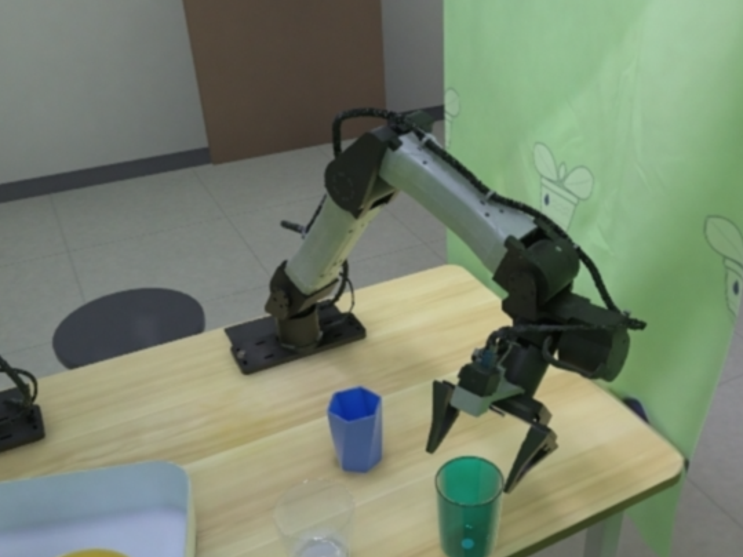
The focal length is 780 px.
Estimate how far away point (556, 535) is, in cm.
90.5
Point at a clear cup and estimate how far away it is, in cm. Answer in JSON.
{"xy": [321, 516], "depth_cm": 86.9}
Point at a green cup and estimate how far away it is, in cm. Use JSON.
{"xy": [466, 491], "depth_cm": 88.5}
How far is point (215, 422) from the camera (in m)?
1.05
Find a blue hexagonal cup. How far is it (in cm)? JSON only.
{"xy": [356, 425], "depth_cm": 93.0}
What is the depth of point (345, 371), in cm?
115.2
